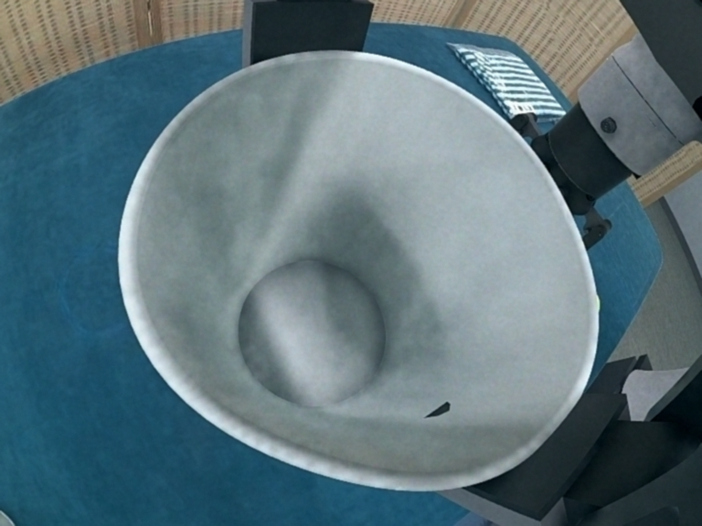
Verify: the white paper cup at <340, 310> has smaller depth from the camera than the spot at <391, 13>. Answer yes or no. -> Yes.
Verify: the spot at <421, 249> has smaller depth from the camera than the spot at <16, 318>. Answer yes or no. -> Yes.
Verify: the spot at <63, 422> has smaller depth from the camera than the spot at <236, 229>. Answer yes or no. -> No.
